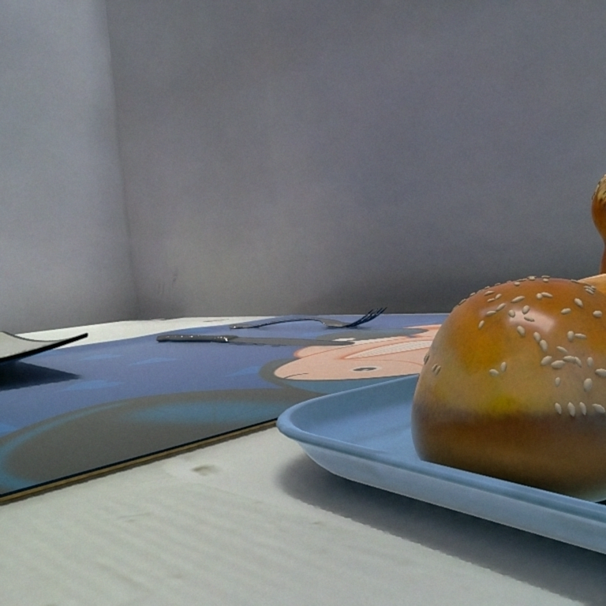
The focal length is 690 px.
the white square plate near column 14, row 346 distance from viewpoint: 52.0 cm
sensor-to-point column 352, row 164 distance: 80.7 cm
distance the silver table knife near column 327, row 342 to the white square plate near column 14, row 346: 23.8 cm
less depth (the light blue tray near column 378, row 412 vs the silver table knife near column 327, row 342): the light blue tray
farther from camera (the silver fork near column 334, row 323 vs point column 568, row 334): the silver fork near column 334, row 323
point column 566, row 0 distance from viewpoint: 60.5 cm
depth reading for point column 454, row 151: 70.8 cm
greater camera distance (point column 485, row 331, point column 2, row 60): point column 2, row 60
